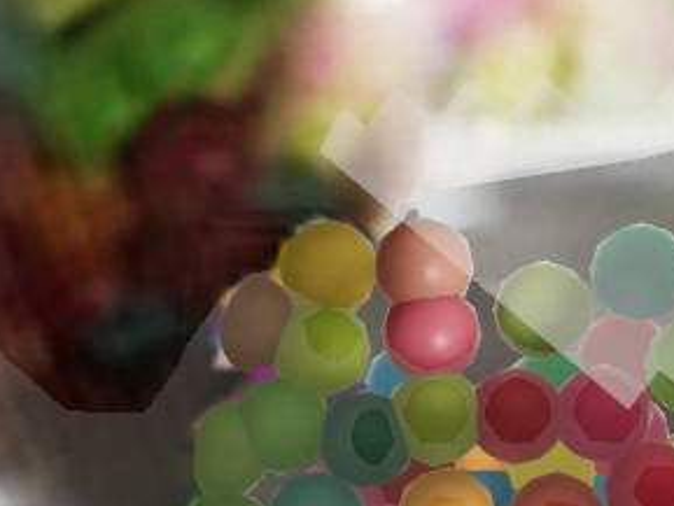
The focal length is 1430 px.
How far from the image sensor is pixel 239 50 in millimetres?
104

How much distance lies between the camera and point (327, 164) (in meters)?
0.109

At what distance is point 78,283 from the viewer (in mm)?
103

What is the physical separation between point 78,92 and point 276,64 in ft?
0.047

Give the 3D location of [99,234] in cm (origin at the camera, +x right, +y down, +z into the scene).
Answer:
(-1.7, -0.1, 10.2)

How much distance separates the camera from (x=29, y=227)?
102mm

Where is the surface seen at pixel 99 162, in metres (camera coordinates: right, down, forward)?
(-0.017, -0.006, 0.102)

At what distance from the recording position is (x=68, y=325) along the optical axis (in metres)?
0.103

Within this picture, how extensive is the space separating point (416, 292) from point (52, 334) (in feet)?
0.090

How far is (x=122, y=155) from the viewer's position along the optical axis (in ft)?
0.335

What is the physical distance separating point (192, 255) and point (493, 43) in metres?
0.027

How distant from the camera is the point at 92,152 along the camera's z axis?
0.102 m

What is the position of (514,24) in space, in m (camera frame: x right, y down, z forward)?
(0.013, -0.017, 0.107)

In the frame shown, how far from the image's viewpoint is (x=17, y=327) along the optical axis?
103mm

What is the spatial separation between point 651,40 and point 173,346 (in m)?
0.042

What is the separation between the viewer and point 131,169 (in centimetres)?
10.2
